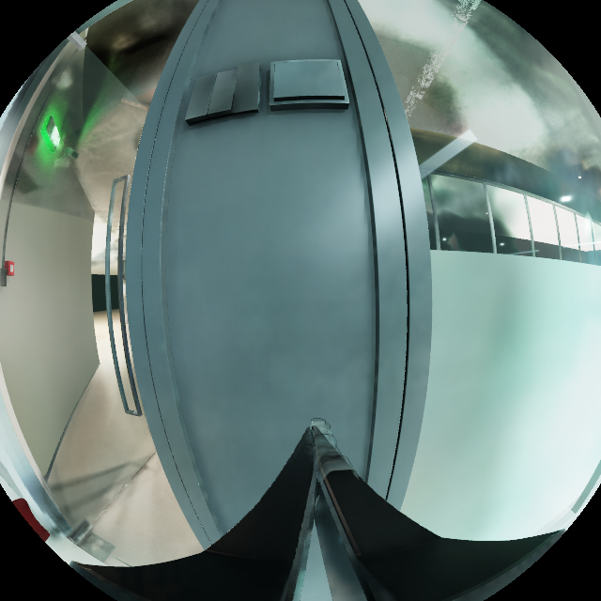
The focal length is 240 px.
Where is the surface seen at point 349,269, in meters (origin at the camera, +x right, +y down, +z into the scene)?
(0.045, -0.029, 0.216)

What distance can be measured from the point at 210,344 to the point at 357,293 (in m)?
0.148

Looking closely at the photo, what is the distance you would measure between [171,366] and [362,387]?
0.644 feet

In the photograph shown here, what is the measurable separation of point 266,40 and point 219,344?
41.5 centimetres

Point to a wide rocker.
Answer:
(287,84)

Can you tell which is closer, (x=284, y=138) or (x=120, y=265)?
(x=284, y=138)

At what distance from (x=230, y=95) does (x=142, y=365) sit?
0.318 m

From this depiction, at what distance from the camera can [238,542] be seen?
0.090 ft

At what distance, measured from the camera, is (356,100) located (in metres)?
0.197

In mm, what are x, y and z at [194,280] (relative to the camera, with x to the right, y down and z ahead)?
(-103, -20, 221)

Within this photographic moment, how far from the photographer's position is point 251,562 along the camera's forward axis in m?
0.023

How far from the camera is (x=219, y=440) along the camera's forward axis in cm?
23.1

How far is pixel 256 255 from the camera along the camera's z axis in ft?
0.716

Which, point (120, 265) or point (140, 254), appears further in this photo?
point (120, 265)

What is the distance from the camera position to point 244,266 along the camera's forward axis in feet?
0.718

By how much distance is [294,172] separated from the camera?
213 millimetres

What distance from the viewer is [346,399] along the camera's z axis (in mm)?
223
